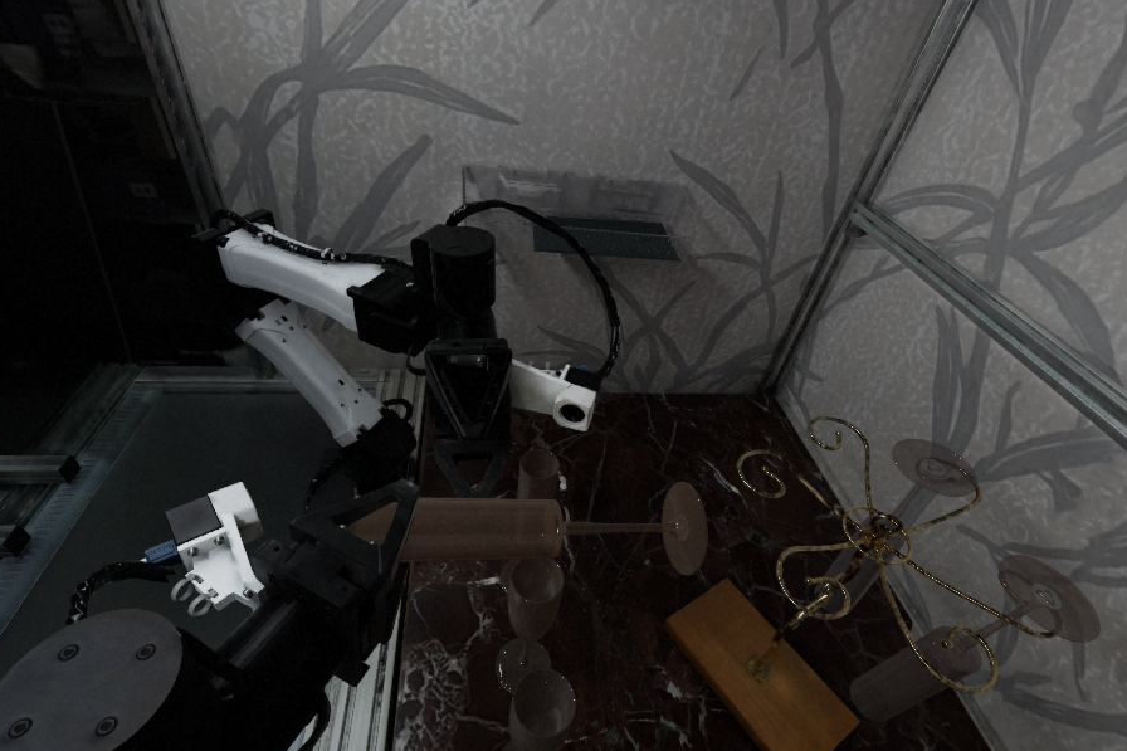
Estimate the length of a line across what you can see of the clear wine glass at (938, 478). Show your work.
Physical span: about 6.5 cm
Edge pixels: (908, 478), (977, 478)
Span in the image = 977 - 908 = 69 px
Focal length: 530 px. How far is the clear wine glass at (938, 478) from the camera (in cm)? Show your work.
Distance from the camera = focal length * physical span / span in the image = 530 * 6.5 / 69 = 49.9 cm
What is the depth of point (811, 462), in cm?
97.3
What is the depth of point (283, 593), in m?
0.29
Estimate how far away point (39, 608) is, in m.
0.67
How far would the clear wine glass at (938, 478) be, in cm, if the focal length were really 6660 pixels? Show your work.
Distance from the camera = focal length * physical span / span in the image = 6660 * 6.5 / 69 = 627.4 cm
